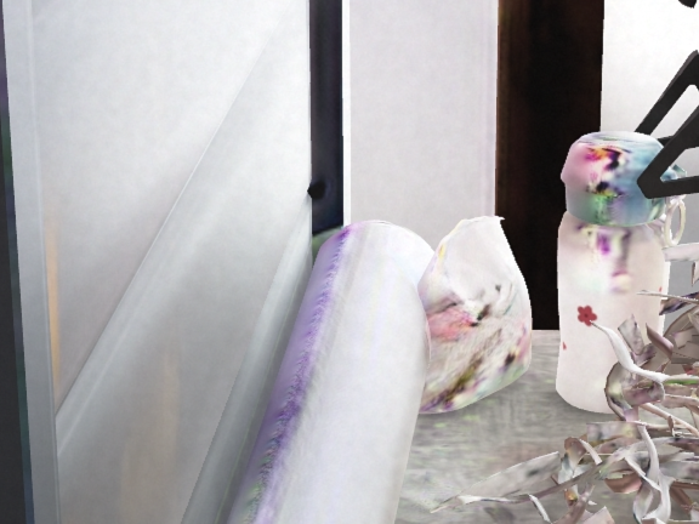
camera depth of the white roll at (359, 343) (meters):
1.30
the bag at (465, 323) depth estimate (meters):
1.41
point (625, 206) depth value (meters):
1.38
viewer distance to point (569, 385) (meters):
1.44
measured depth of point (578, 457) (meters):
1.31
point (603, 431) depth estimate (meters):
1.26
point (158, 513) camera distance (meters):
0.93
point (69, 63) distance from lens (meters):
0.73
